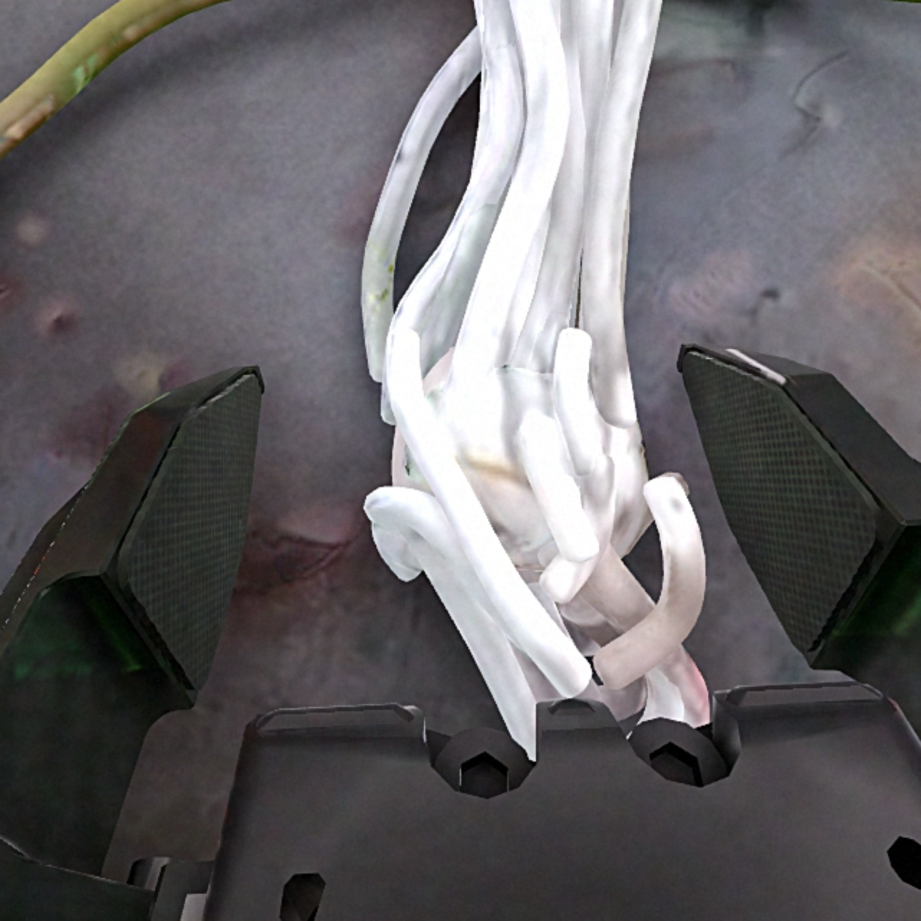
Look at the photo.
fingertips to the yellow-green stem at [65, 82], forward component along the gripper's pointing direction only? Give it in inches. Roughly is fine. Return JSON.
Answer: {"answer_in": 2}
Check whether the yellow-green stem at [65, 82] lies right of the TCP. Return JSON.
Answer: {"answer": false}
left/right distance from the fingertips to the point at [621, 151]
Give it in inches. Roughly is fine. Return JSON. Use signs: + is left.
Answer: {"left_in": -1}
